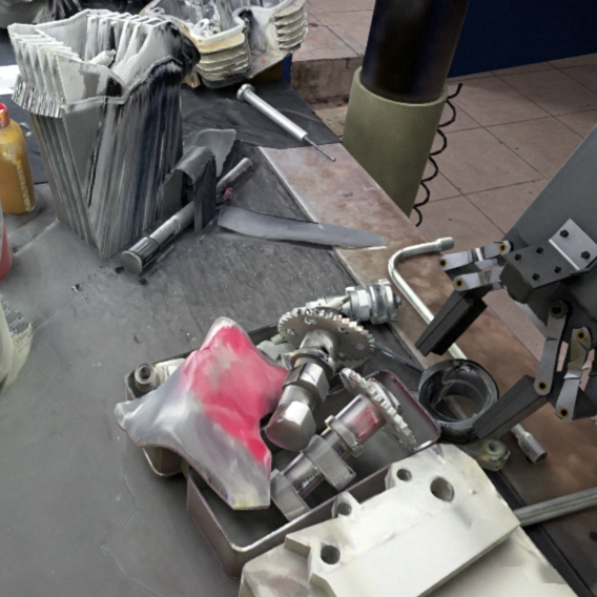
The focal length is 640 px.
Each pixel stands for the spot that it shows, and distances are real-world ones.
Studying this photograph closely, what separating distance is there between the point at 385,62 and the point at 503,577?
0.803 metres

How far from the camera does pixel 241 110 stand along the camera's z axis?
0.792m

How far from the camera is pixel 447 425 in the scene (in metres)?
0.445

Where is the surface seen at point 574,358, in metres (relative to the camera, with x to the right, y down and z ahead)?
(0.161, 0.035, 0.376)

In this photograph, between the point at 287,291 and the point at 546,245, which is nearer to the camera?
the point at 546,245

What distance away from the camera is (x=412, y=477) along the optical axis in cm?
38.6

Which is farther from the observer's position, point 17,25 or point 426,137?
point 426,137

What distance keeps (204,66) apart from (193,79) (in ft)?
0.080

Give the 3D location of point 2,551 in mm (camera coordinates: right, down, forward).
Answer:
(-177, 151, 378)

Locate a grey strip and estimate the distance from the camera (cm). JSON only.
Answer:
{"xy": [327, 231], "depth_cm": 63.8}

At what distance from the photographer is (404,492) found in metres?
0.378

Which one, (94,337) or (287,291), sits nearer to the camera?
(94,337)

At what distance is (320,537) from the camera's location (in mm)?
352

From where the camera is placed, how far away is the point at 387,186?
1.102 meters

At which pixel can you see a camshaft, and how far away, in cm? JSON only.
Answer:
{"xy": [377, 408], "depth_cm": 40.6}

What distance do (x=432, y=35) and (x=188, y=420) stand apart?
0.762m

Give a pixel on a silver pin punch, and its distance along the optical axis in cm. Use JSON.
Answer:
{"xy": [265, 108], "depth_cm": 77.9}

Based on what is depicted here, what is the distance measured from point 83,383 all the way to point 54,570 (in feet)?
0.460

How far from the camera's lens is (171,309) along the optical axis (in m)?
0.540

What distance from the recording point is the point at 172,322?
0.530 meters
